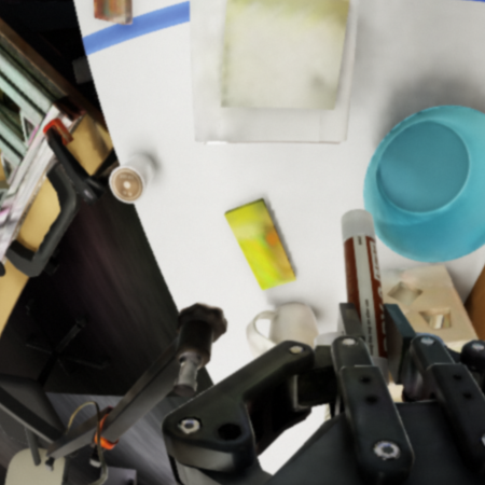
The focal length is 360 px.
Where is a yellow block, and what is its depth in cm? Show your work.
Location: (243, 224)
Opposite edges: (243, 253), (279, 238)
Size in pixels = sqrt((279 - 243)**2 + (253 - 238)**2) = 39 px
True size ~ 5.1 cm
Distance from the camera = focal length * true size / size in pixels = 360 * 5.1 / 39 = 47.1 cm
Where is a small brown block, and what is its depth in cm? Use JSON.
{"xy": [113, 0], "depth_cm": 26.0}
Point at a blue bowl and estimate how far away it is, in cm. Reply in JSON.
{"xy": [455, 161], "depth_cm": 38.7}
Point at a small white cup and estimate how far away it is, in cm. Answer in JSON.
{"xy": [128, 191], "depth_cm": 37.0}
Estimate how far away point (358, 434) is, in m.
0.075
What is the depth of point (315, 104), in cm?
22.1
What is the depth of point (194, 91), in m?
0.226
